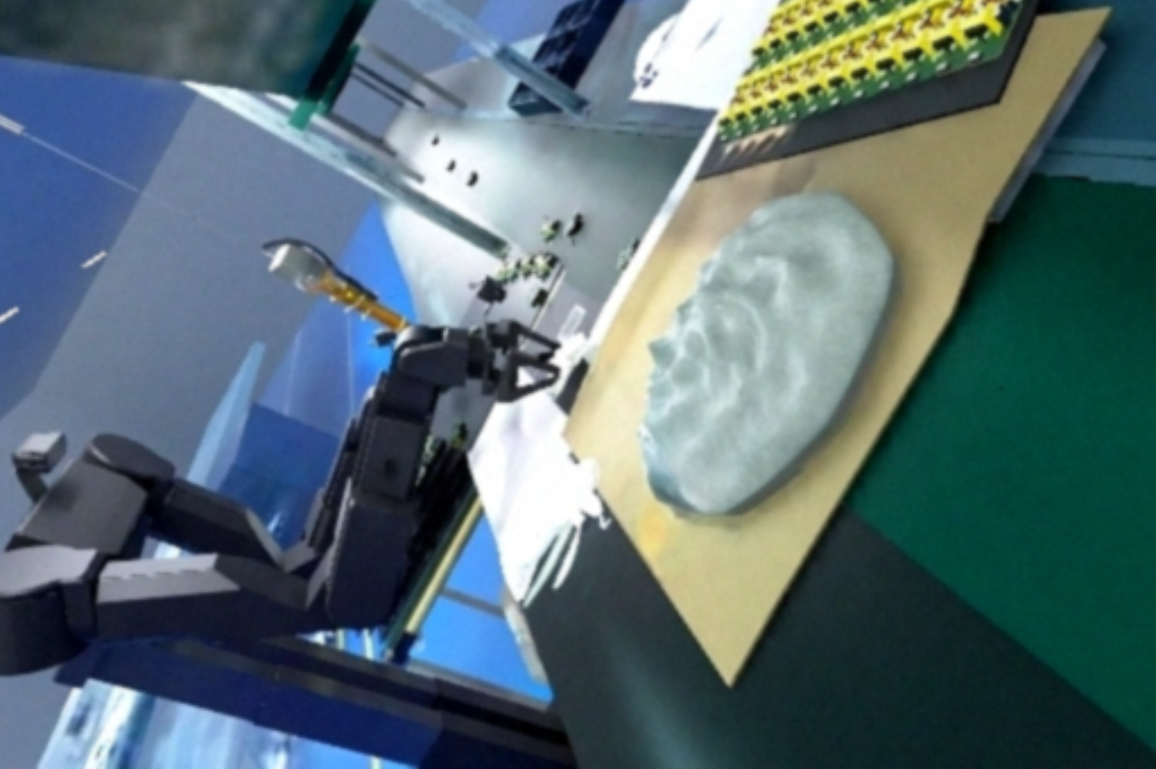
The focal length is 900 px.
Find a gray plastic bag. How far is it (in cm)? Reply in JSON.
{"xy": [790, 315], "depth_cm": 69.5}
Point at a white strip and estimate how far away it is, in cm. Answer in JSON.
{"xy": [616, 297], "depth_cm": 115.6}
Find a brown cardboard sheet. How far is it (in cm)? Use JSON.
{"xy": [926, 186], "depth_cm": 69.5}
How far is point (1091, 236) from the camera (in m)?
0.57
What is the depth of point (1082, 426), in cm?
51.0
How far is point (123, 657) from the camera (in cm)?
123.5
